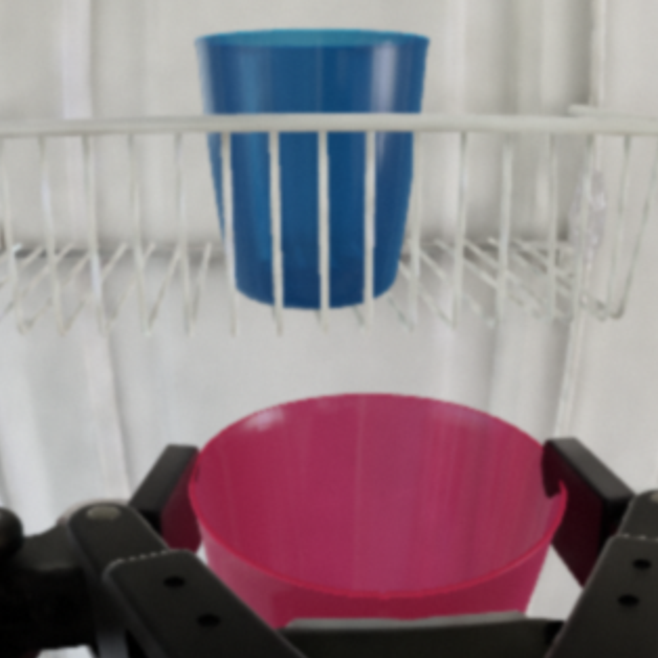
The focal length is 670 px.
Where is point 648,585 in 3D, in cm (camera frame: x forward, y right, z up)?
(6.8, 3.6, -3.1)

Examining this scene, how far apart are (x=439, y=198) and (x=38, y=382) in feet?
0.723

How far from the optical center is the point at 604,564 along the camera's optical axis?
0.075 meters

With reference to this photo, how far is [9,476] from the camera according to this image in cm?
34.4

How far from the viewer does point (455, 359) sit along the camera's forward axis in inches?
13.57

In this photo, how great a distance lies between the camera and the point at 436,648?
71 mm

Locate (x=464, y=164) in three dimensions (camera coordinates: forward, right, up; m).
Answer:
(0.179, 0.038, 0.045)

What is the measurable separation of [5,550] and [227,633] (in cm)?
4.4

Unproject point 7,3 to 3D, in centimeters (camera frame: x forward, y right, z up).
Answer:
(25.3, -14.8, 14.2)

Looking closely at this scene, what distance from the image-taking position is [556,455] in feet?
0.439

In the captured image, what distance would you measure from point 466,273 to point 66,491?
0.806 feet

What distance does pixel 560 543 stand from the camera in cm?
12.9

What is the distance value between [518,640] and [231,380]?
10.68 inches

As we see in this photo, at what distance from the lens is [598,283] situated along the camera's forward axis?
32.6cm

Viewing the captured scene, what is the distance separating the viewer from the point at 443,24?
27.6cm

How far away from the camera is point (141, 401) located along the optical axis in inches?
13.41

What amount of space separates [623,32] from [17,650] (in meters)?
0.329

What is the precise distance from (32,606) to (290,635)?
4.4cm
